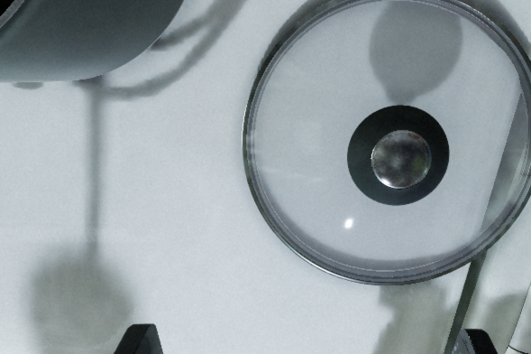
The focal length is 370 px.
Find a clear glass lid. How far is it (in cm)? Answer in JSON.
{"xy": [427, 119], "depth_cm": 19.0}
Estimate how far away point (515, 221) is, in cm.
25.3
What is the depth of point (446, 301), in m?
0.271
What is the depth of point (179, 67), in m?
0.242
